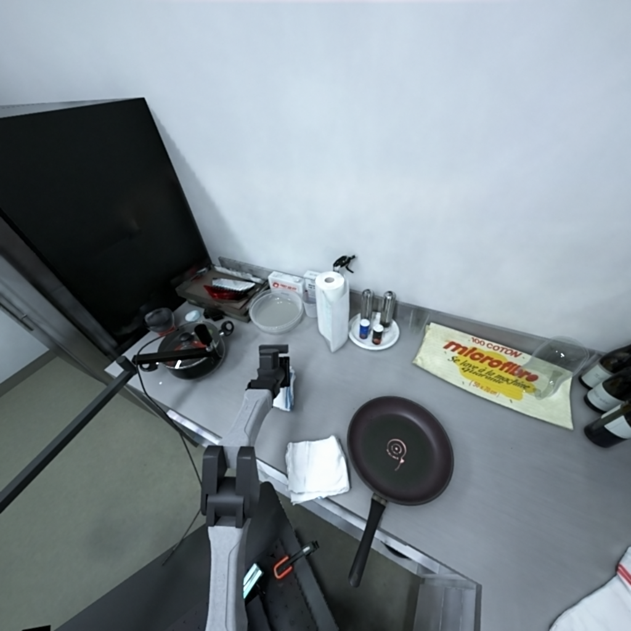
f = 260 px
**Please give distance of the large clear glass at 541,366 from the yellow printed cloth at 463,352.**
Approximately 25.7 centimeters.

**What depth does the camera see the dark frying pan at 392,457 at?**
Approximately 81.7 centimeters.

**is the clear plastic bowl at 285,304 further away than 60 centimeters from cam**
Yes.

